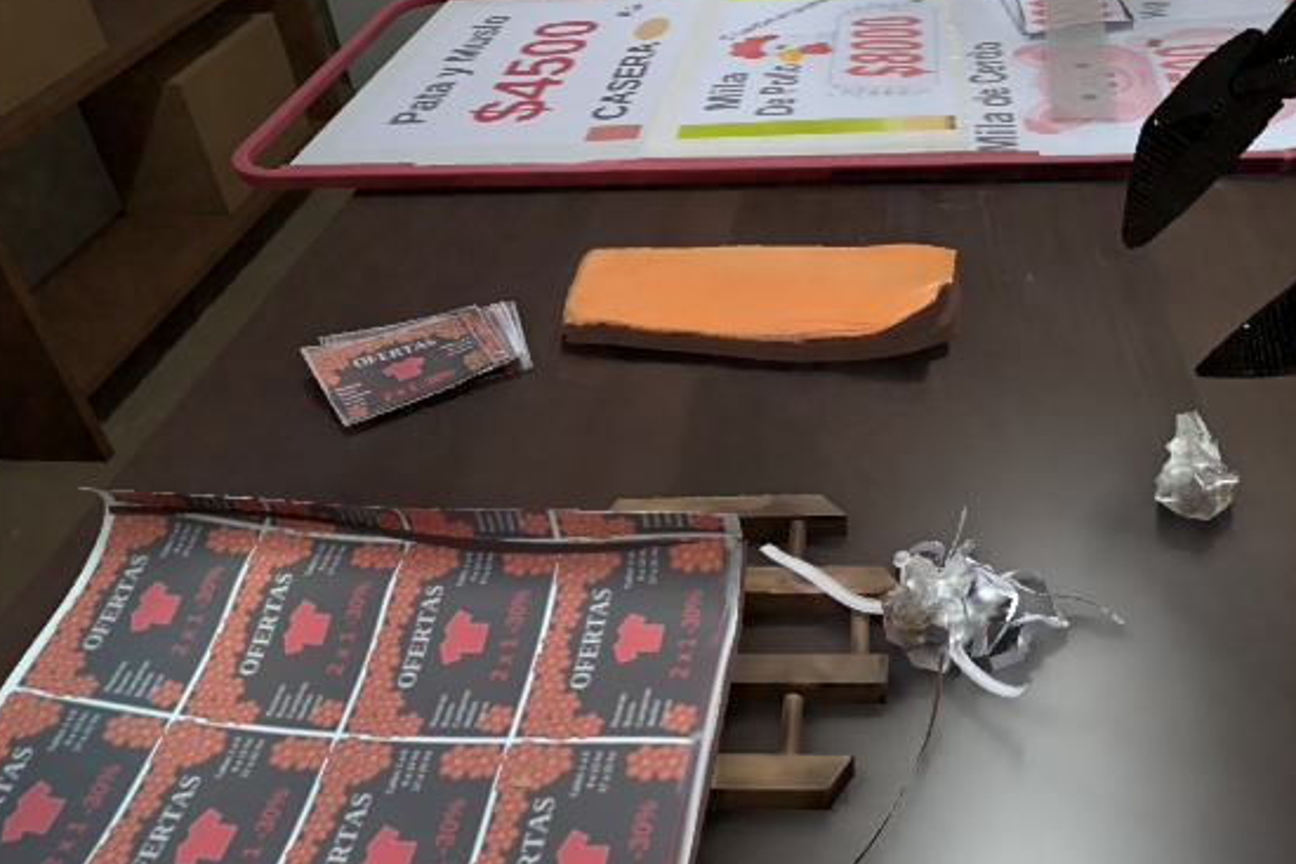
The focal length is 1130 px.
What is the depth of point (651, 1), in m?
1.14
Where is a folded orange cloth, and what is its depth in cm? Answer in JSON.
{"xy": [896, 302], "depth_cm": 64.8}
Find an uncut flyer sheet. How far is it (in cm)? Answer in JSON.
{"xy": [248, 735], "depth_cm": 46.0}
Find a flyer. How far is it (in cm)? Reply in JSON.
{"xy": [448, 356], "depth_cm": 66.8}
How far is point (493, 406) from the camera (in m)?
0.64
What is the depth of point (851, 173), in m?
0.81
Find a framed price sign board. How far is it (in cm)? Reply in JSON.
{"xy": [573, 109], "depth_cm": 93.6}
